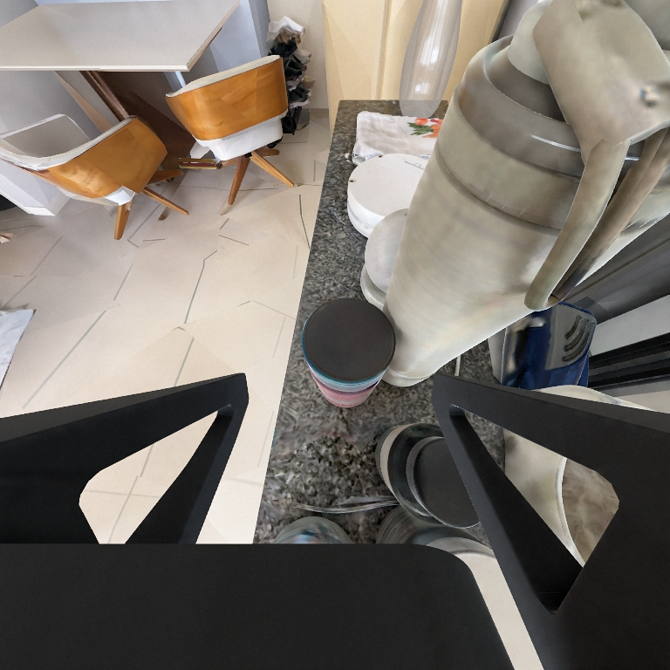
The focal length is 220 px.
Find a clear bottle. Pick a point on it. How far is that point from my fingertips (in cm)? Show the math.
Where the fingertips would meet: pixel (340, 387), depth: about 9.7 cm
Clear bottle: pixel (430, 36), depth: about 39.1 cm
Ahead = object depth - fingertip depth = 39.1 - 9.7 = 29.4 cm
Right of the fingertips: about 16.4 cm
Down from the fingertips: about -54.2 cm
Distance = sqrt(ahead^2 + right^2 + down^2) = sqrt(29.4^2 + 16.4^2 + (-54.2)^2) = 63.8 cm
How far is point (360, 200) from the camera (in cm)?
33.2
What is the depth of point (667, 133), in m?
0.043
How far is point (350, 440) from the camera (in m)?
0.253
